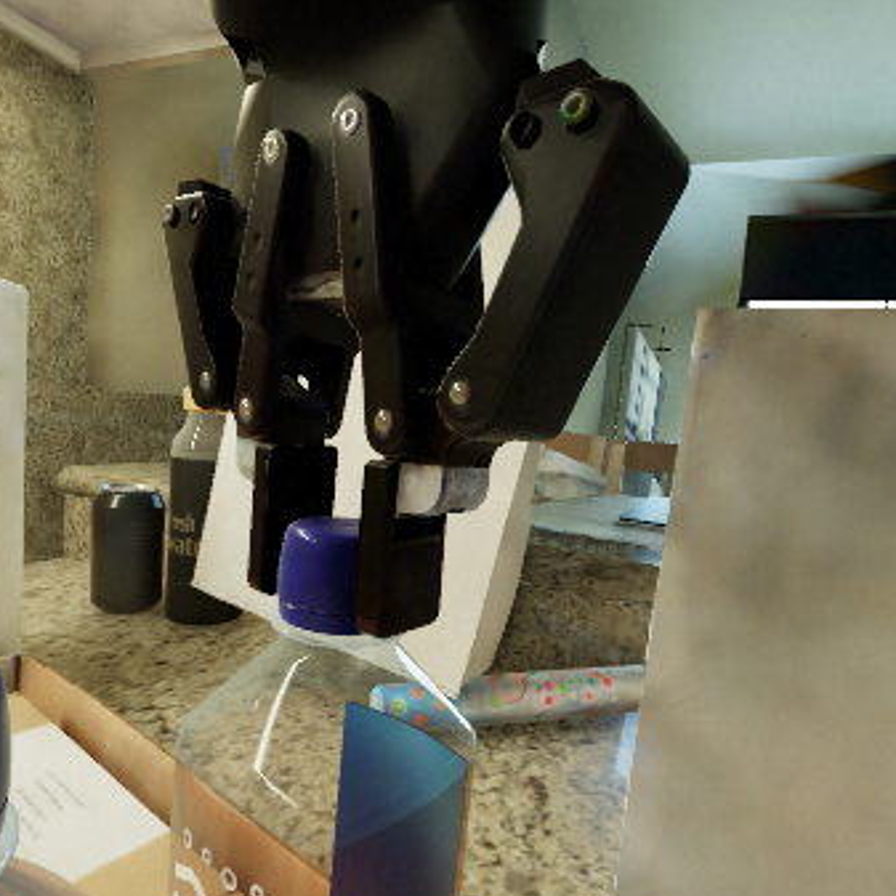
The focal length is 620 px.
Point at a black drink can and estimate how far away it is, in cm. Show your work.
Position in the image: (126, 509)
Edges: (127, 484), (127, 613)
Apparent span = 613 - 484 = 129 px
Real span ≈ 12.4 cm
Depth = focal length * real span / apparent span = 620 * 12.4 / 129 = 59.6 cm
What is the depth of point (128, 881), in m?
0.240
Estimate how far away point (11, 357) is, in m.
0.400
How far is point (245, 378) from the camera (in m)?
0.148
